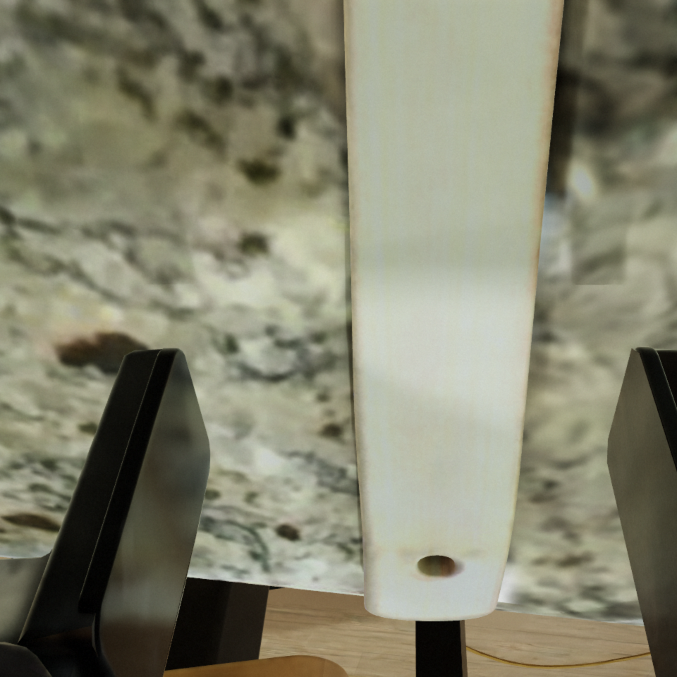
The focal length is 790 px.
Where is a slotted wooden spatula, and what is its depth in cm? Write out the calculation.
Pixel: (446, 396)
Opposite edges: (351, 310), (534, 310)
Span in pixels = 534 - 351 = 183 px
Actual span ~ 2.5 cm
Depth = focal length * actual span / span in pixels = 790 * 2.5 / 183 = 10.8 cm
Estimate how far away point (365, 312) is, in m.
0.11
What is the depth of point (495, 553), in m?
0.15
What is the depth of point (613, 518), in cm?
15.4
